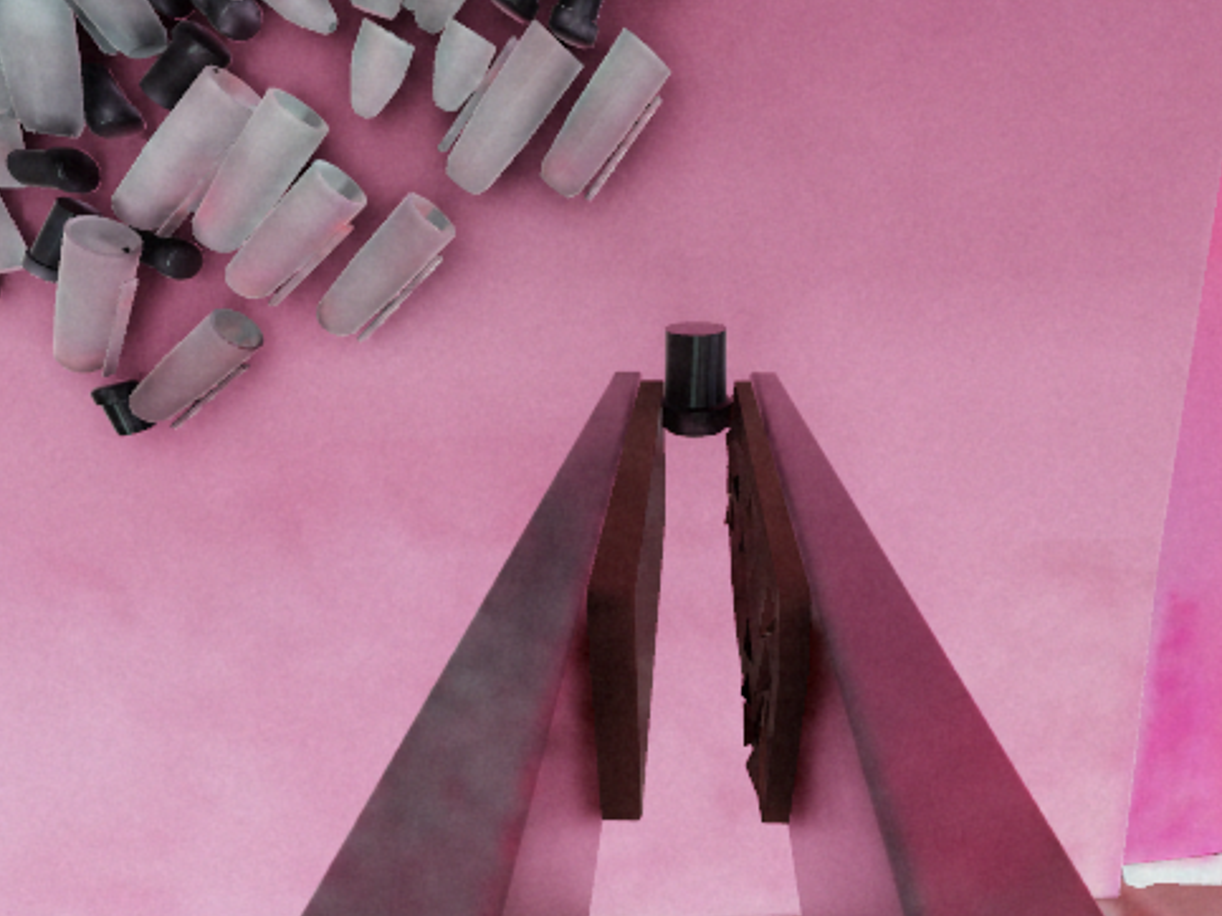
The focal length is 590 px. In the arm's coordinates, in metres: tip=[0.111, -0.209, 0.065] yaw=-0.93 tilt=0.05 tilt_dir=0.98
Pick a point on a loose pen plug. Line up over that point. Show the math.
Loose pen plug: at (580, 8)
Spot straight below the gripper: (697, 358)
Gap right in the image ≈ -0.021 m
Gap up in the image ≈ 0.064 m
Image right, in the arm's axes = (cos(yaw), sin(yaw)) = (cos(-0.93), sin(-0.93)) = (0.598, -0.802)
Image up, in the arm's axes = (-sin(yaw), cos(yaw)) = (0.802, 0.598)
Move = gap right × image right + gap up × image up = -0.021 × (0.598, -0.802) + 0.064 × (0.802, 0.598) = (0.039, 0.055) m
Goal = tip + move = (0.111, -0.209) + (0.039, 0.055) = (0.150, -0.154) m
Distance to move = √(0.039² + 0.055²) = 0.067 m
Lined up already (within 0.02 m)? 0.067 ≥ 0.02, so no
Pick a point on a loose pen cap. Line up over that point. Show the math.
Loose pen cap: at (41, 67)
Spot straight below the gripper: (697, 358)
Gap right in the image ≈ -0.112 m
Gap up in the image ≈ 0.054 m
Image right, in the arm's axes = (cos(yaw), sin(yaw)) = (cos(-0.93), sin(-0.93)) = (0.598, -0.802)
Image up, in the arm's axes = (-sin(yaw), cos(yaw)) = (0.802, 0.598)
Move = gap right × image right + gap up × image up = -0.112 × (0.598, -0.802) + 0.054 × (0.802, 0.598) = (-0.024, 0.122) m
Goal = tip + move = (0.111, -0.209) + (-0.024, 0.122) = (0.087, -0.087) m
Distance to move = √((-0.024)² + 0.122²) = 0.124 m
Lined up already (within 0.02 m)? 0.124 ≥ 0.02, so no
